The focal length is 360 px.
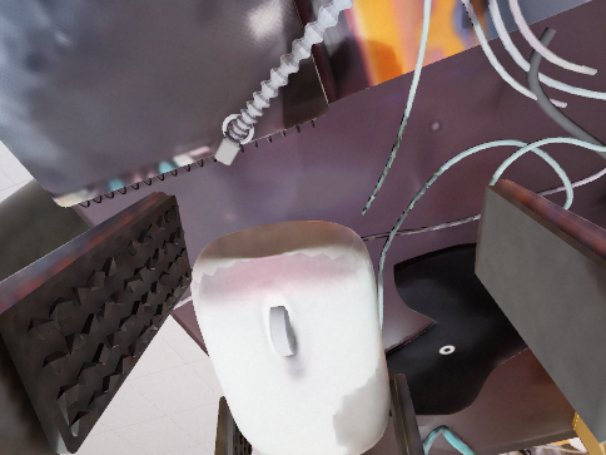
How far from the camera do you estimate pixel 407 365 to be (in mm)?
325

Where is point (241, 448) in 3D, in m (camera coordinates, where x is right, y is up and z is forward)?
(-0.024, -0.088, 0.146)

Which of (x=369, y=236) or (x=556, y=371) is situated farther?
(x=369, y=236)

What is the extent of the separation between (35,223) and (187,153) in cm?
37.2

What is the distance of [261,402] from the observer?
0.12 meters

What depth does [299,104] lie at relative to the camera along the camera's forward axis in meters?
0.19

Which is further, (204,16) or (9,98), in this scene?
(9,98)

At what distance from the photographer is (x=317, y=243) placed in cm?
10.5

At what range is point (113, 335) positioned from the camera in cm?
6.4

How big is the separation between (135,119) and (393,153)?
0.15 metres

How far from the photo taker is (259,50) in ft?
0.59

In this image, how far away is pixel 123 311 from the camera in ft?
0.23

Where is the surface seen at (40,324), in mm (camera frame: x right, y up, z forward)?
(-34, -12, 49)

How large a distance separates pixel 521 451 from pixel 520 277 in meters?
1.04

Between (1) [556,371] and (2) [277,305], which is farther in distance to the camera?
(2) [277,305]

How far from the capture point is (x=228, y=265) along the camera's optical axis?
4.18 inches

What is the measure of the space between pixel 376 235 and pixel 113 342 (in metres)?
0.21
